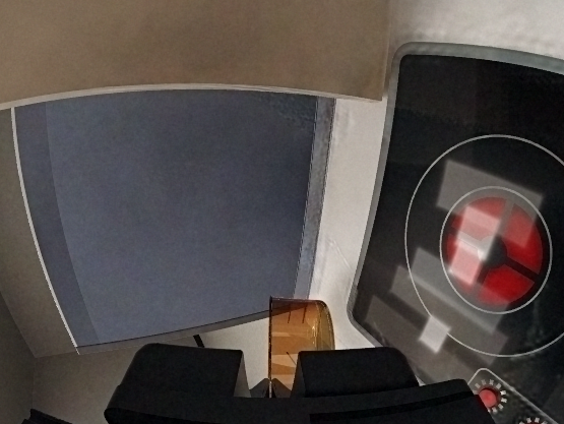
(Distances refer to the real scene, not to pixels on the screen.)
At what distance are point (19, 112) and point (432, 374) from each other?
0.414 meters

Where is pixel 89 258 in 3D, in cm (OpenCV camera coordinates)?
(-22.9, 5.4, 30.2)

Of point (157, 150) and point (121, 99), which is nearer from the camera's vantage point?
point (121, 99)

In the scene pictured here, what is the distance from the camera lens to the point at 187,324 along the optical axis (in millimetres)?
405

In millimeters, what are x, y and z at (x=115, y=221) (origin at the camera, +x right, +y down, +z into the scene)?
(-189, 9, 303)

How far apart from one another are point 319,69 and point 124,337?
41.7cm

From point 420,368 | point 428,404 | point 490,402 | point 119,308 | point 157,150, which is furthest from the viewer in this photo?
point 119,308

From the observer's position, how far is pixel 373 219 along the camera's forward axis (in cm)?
18.0

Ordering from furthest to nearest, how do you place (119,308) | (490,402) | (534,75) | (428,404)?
(119,308) → (490,402) → (534,75) → (428,404)

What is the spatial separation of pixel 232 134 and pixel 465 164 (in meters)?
0.262

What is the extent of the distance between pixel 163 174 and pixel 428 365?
1.001 ft

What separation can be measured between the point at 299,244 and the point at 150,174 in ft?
0.774

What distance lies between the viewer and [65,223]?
274mm

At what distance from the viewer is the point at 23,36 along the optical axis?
66 mm

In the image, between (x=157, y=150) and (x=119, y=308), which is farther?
(x=119, y=308)

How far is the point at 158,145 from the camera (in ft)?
0.972

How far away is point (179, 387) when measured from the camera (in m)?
0.038

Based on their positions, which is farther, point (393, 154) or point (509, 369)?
point (393, 154)

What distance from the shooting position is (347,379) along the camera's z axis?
1.63 inches

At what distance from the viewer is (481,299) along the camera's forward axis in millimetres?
120

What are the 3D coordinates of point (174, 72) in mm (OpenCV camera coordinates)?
(-42, -55, 104)

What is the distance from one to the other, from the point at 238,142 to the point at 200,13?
0.790 feet

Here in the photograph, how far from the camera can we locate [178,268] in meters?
0.364
